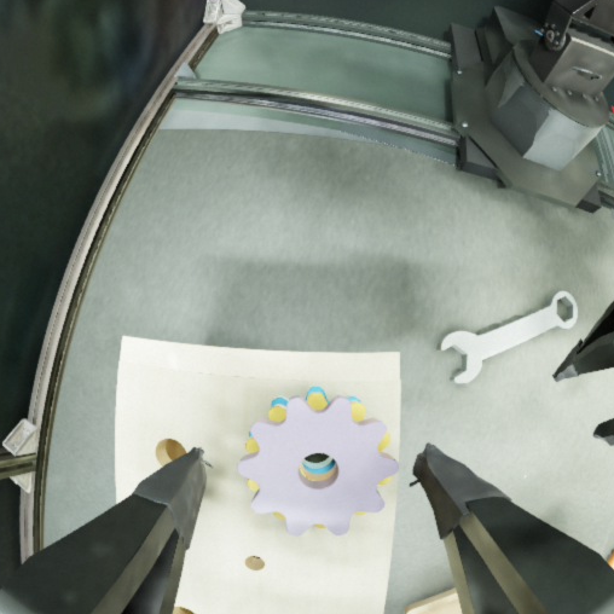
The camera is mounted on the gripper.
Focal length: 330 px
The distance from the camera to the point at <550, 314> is 10.2 inches.
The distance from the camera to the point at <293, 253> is 11.1 inches.
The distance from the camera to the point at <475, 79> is 11.2 inches.
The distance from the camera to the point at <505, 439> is 9.8 inches.
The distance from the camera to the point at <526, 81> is 8.0 inches.
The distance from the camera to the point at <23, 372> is 9.1 inches.
